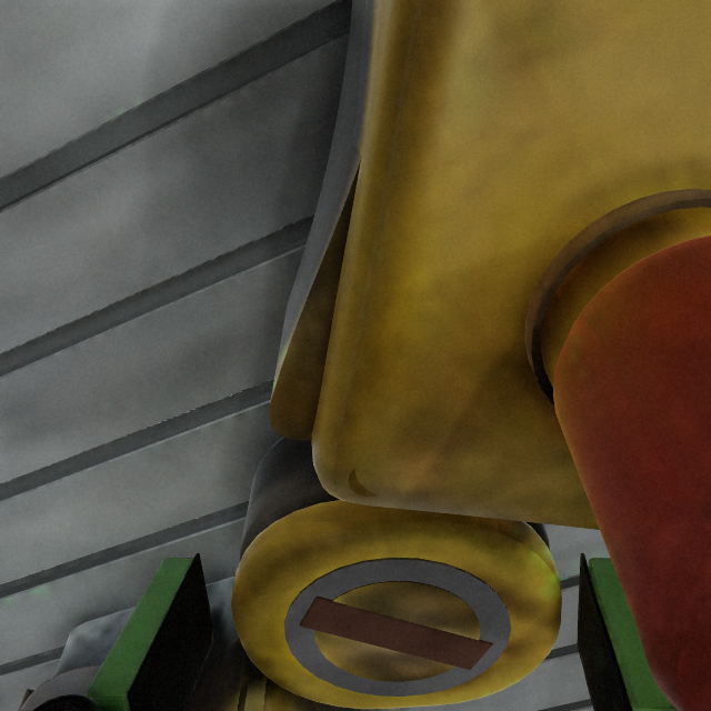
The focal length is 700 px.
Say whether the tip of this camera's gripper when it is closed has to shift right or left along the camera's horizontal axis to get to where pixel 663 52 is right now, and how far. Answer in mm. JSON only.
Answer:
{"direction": "right", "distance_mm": 22}

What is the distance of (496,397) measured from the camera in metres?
0.089

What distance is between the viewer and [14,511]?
0.176 metres

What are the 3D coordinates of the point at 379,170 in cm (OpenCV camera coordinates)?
(0.3, -2.0, 7.7)

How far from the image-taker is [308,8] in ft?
0.363

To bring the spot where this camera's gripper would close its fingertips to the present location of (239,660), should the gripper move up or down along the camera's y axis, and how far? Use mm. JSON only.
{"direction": "down", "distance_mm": 23}

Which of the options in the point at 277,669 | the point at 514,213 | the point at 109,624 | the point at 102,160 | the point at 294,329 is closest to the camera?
the point at 514,213

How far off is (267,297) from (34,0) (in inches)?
2.46

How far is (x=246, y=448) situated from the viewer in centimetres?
16.3

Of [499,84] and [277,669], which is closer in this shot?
[499,84]

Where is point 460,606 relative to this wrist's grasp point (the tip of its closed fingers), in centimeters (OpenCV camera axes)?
(1.2, 0.1, -2.0)

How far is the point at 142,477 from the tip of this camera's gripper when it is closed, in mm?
63

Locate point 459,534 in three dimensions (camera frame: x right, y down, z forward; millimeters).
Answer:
(18, 32, 125)

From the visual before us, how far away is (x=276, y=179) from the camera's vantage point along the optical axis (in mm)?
126

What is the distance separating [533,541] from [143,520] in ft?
0.323

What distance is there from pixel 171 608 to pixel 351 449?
0.200 feet

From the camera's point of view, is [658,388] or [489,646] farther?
[489,646]

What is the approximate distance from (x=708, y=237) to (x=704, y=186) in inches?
0.54

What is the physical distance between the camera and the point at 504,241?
7.8 centimetres

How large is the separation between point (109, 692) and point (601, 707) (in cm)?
8.4

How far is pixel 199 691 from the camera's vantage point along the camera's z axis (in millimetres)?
161

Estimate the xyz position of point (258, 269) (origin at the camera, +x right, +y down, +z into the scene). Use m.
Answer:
(-0.019, -0.017, 0.137)

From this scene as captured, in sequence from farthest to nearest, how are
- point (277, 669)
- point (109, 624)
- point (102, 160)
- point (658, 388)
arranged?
point (109, 624) → point (277, 669) → point (102, 160) → point (658, 388)

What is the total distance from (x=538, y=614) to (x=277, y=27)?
0.116 m

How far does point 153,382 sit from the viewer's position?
15.3 cm

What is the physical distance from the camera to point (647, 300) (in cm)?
6.1

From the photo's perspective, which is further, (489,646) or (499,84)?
(489,646)
